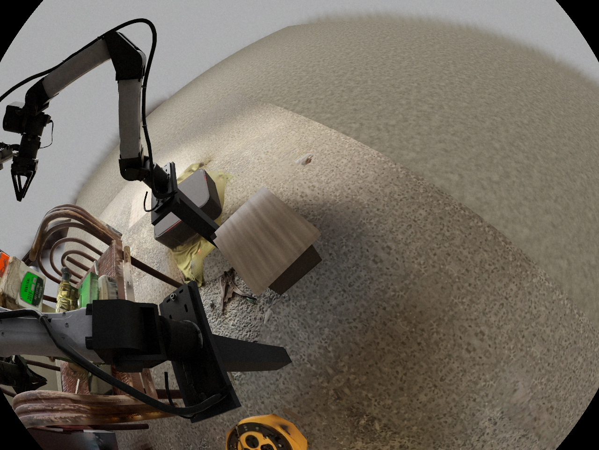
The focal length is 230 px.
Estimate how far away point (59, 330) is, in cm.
15.0
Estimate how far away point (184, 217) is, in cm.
65.2
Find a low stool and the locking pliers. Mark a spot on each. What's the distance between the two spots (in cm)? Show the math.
Low stool: pixel (274, 229), depth ≈ 62.0 cm
Locking pliers: pixel (227, 280), depth ≈ 80.1 cm
Offset across the image ≈ 26.8 cm
Depth offset = 80.1 - 62.0 = 18.1 cm
Distance = √(offset across the image² + depth offset²) = √(26.8² + 18.1²) = 32.3 cm
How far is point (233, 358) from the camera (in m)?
0.354
